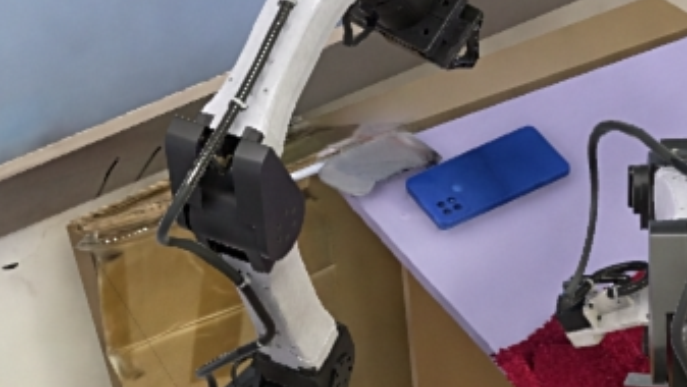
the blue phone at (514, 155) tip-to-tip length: 0.16 meters
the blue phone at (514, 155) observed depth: 2.40 meters
